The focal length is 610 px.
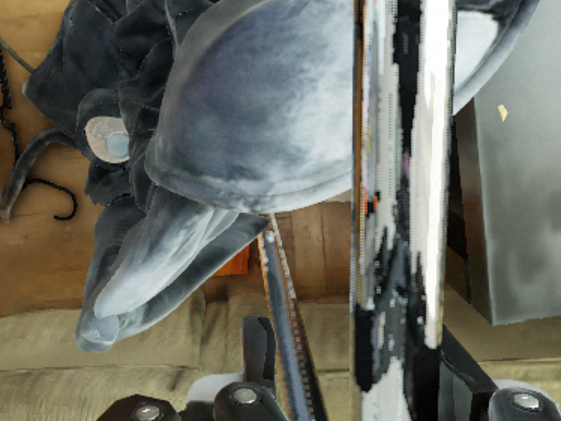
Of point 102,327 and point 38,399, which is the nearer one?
point 102,327

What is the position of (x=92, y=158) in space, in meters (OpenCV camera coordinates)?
(-0.229, -0.064, 0.723)

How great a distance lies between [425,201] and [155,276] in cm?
18.3

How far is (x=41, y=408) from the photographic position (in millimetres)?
614

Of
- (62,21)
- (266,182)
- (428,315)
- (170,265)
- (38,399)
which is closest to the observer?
(428,315)

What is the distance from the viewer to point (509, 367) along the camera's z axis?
0.72 metres

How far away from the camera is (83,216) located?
3.244ft

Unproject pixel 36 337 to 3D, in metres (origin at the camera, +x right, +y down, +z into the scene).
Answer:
(-0.361, 0.189, 0.874)

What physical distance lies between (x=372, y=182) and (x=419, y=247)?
0.02 m

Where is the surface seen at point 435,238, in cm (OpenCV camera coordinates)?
(3.2, 0.6, 13.1)

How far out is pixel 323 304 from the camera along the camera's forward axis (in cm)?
103.7

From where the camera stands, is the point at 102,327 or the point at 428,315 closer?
the point at 428,315

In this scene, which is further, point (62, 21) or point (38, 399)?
point (62, 21)

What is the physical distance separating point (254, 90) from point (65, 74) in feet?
2.40

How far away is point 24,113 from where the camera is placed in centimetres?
94.3

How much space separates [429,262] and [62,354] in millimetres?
781

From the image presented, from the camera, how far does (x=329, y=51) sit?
0.20 meters

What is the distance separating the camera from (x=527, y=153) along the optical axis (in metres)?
0.56

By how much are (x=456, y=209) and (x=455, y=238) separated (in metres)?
0.14

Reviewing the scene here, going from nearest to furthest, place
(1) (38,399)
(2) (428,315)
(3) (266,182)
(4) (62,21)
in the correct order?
1. (2) (428,315)
2. (3) (266,182)
3. (1) (38,399)
4. (4) (62,21)

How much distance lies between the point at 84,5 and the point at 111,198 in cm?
32.9

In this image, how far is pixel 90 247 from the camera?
100.2 centimetres

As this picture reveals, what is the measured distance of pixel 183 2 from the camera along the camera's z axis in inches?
23.64
